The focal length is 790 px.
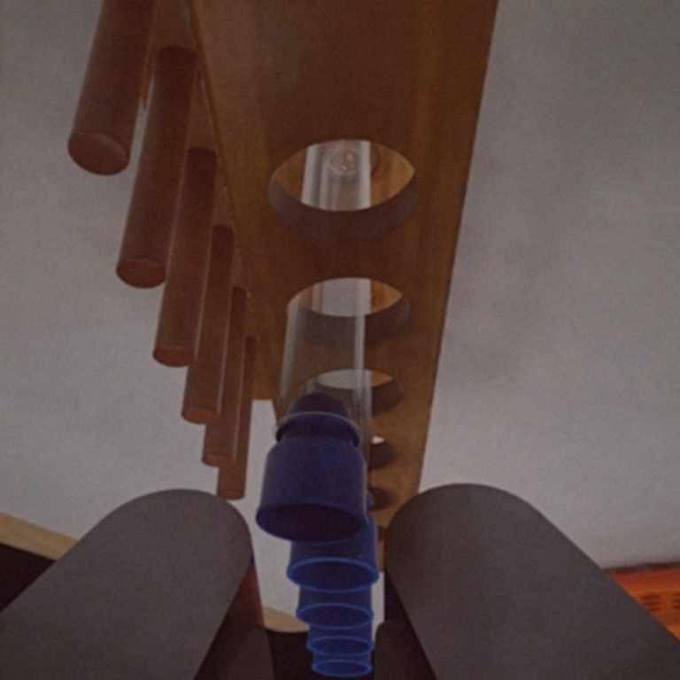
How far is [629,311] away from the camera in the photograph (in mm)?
285

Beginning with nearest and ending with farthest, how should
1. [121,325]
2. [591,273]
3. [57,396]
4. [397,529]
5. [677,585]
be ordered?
[397,529]
[591,273]
[121,325]
[57,396]
[677,585]

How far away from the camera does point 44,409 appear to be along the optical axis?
1.135ft

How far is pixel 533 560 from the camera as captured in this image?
90 millimetres

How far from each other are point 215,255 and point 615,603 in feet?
0.506

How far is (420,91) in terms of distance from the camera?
96 millimetres

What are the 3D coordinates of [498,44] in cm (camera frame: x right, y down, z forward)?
(3.8, -7.0, 18.8)

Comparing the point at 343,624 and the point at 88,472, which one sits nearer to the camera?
the point at 343,624

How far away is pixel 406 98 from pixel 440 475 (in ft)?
1.104

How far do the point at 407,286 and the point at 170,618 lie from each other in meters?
0.066

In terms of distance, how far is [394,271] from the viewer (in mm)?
126

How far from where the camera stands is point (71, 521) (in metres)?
0.470

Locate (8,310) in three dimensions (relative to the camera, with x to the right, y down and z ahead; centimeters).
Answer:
(-11.8, -1.1, 28.1)

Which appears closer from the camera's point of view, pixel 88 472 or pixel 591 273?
pixel 591 273

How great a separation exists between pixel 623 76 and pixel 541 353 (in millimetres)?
134

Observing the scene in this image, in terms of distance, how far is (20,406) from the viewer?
34.4 centimetres

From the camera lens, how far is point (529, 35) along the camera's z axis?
186 millimetres

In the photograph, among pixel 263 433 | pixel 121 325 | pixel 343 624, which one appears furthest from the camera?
pixel 263 433

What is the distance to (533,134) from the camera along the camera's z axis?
0.212m

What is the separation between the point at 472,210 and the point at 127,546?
17.0cm

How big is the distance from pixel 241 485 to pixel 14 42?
138mm

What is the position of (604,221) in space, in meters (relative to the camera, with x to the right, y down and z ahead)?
(0.081, -0.036, 0.243)

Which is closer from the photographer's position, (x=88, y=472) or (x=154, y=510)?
(x=154, y=510)
